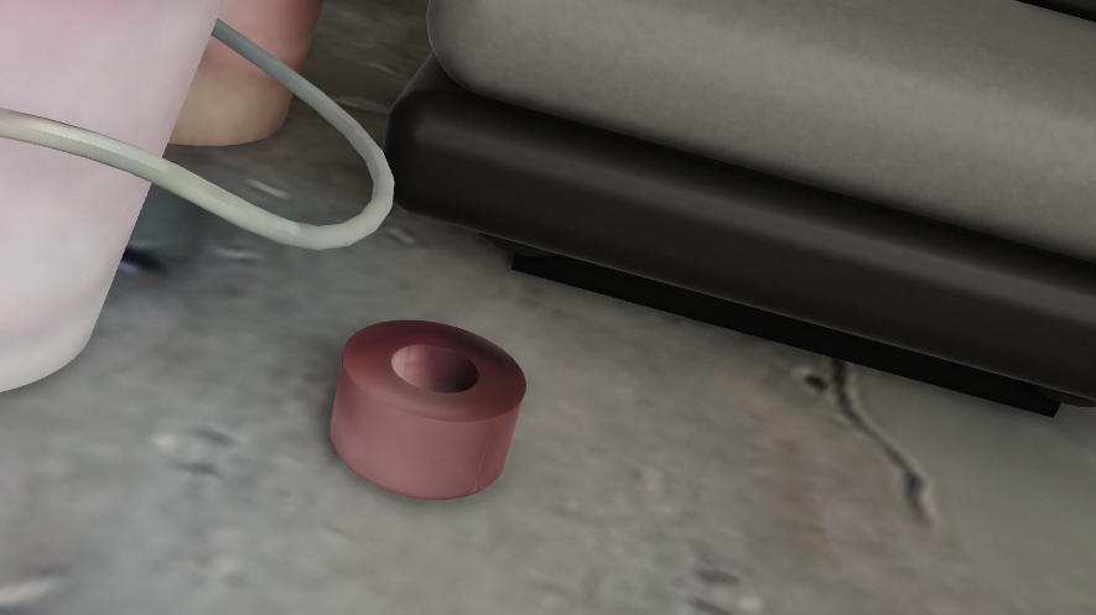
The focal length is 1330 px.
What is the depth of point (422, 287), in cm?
75.5
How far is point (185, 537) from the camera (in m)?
0.539
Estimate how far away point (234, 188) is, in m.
0.805
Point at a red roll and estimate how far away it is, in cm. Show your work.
Pixel: (398, 410)
Edge pixels: (335, 392), (514, 428)
Size in pixels = sqrt((514 - 335)**2 + (428 - 392)**2) = 183 px
Real size ~ 8.1 cm
Depth = focal length * real size / size in pixels = 1330 * 8.1 / 183 = 58.9 cm
